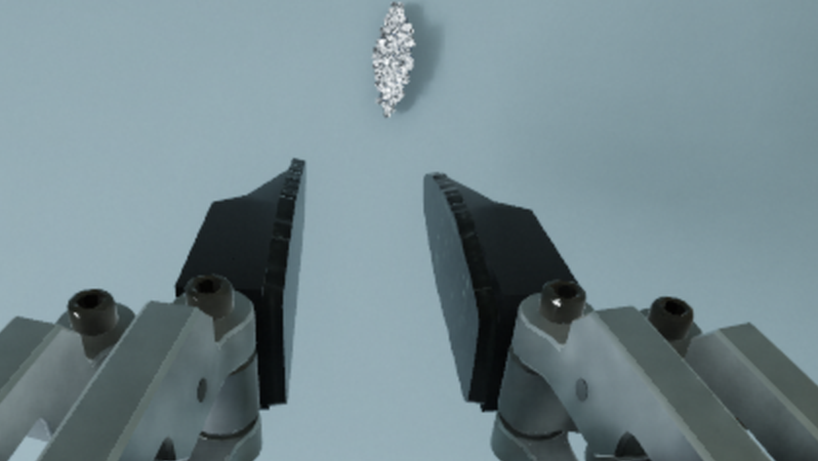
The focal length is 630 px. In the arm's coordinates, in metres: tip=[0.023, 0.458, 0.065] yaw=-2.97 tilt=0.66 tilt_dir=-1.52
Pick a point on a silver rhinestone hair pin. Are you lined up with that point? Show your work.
Silver rhinestone hair pin: at (389, 51)
Where the gripper would land if lowered straight down: (334, 235)
Error right in the image ≈ 0.017 m
Error up in the image ≈ 0.063 m
Image right, in the arm's axes = (cos(yaw), sin(yaw)) = (cos(-2.97), sin(-2.97)) = (-0.985, -0.171)
Image up, in the arm's axes = (-sin(yaw), cos(yaw)) = (0.171, -0.985)
Move = error right · image right + error up · image up = 0.017 · (-0.985, -0.171) + 0.063 · (0.171, -0.985) = (-0.006, -0.065) m
Goal = tip + move = (0.023, 0.458) + (-0.006, -0.065) = (0.017, 0.393) m
Distance to move = √((-0.006)² + (-0.065)²) = 0.065 m
Lined up (within 0.02 m)? 0.065 ≥ 0.02, so no
